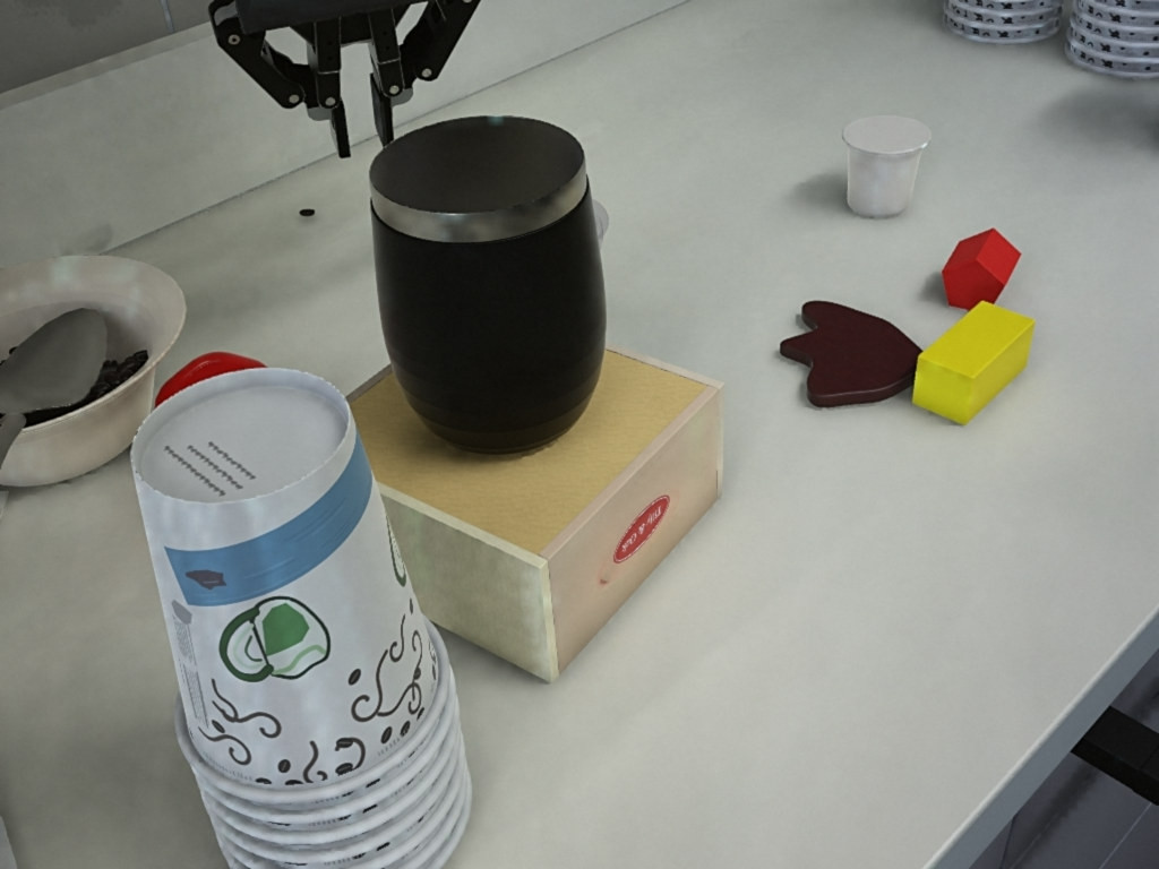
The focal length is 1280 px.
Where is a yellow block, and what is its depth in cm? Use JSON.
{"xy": [972, 373], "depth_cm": 57.9}
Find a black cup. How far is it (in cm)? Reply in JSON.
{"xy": [444, 275], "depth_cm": 43.8}
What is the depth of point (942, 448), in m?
0.585
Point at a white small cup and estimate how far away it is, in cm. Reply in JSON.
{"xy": [892, 175], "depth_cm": 73.0}
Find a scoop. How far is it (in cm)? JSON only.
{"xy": [73, 336], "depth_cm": 63.1}
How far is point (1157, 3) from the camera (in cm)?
85.0
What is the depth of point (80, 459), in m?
0.592
